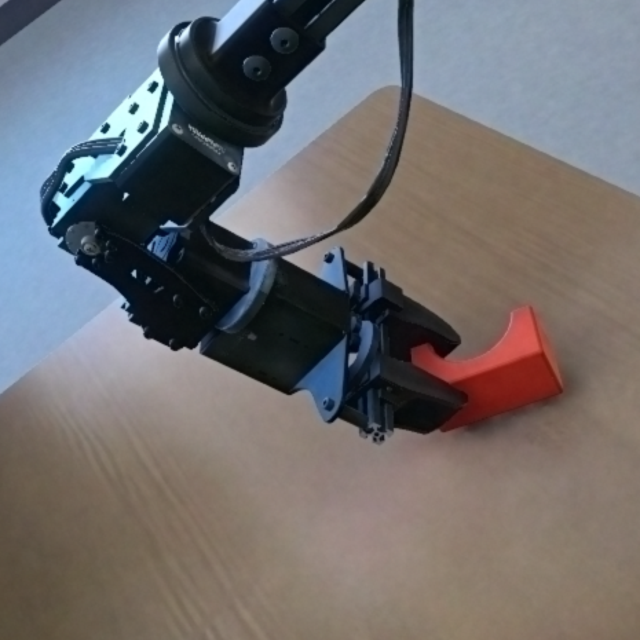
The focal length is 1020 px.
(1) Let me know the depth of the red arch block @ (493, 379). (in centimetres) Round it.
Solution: Around 43 centimetres.
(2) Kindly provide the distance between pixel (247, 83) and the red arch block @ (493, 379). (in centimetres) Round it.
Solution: Around 17 centimetres.
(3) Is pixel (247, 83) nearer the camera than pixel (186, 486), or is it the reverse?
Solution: Pixel (247, 83).
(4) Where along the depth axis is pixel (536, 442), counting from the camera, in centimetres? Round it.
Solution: Around 44 centimetres.
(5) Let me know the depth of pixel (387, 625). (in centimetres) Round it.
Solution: Around 41 centimetres.
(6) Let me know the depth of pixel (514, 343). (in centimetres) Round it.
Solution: Around 43 centimetres.
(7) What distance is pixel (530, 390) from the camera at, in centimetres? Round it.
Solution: Around 44 centimetres.
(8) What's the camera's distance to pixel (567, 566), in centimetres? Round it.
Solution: Around 39 centimetres.
